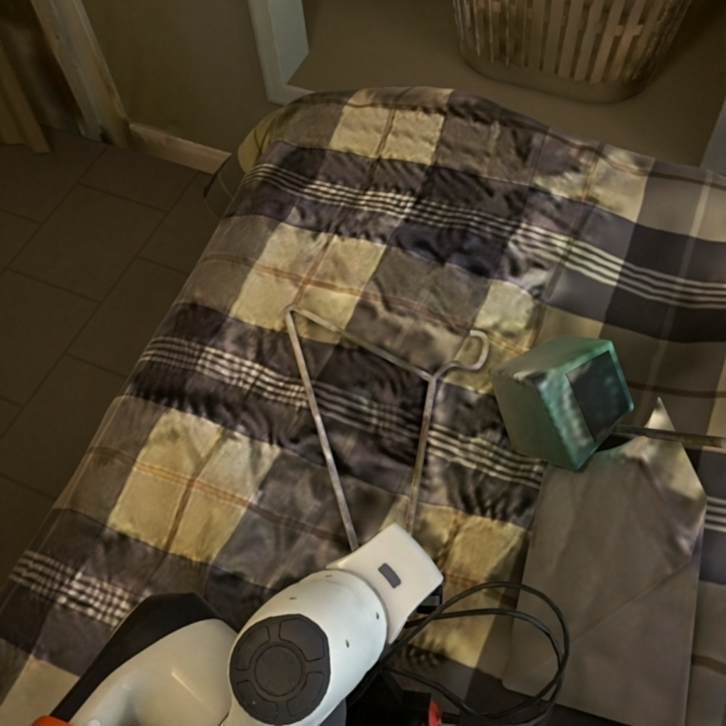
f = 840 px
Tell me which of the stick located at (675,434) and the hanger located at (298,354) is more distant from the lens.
The hanger
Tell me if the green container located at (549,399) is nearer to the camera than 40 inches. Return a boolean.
True
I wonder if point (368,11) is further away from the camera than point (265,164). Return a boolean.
True
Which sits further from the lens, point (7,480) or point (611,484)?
Point (7,480)
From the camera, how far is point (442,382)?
Approximately 40.3 inches
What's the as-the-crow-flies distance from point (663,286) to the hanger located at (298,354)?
Approximately 19.0 inches
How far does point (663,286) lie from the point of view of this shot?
Approximately 42.8 inches
